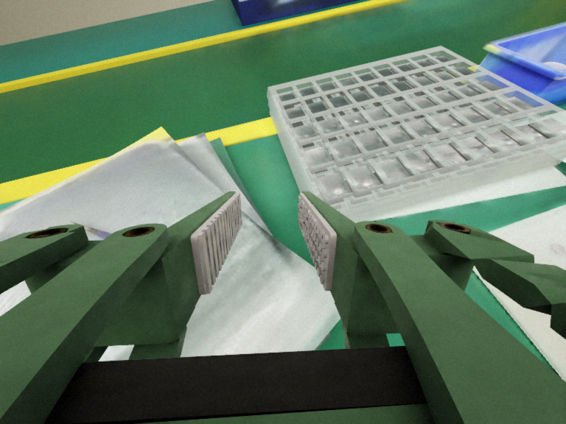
Q1. What's the distance to the point at (318, 157) from the camera position? Round it. Say it as you would aloud.
A1. eighteen centimetres

Q2. Between the white paper at (550, 174) and the point at (278, 269), which is nearer the lens?
A2. the point at (278, 269)

Q3. Work out how far the point at (299, 322) is from the camera's viewpoint. Round it. Say it as you would aloud.
A3. eleven centimetres

Q4. Please tell me the depth of the point at (46, 231) as seen from the camera. Round it. Say it as you would aloud.
A4. four centimetres

Q5. Is the point at (535, 242) nearer to the camera than the point at (57, 148), or the other way round?
A5. the point at (535, 242)

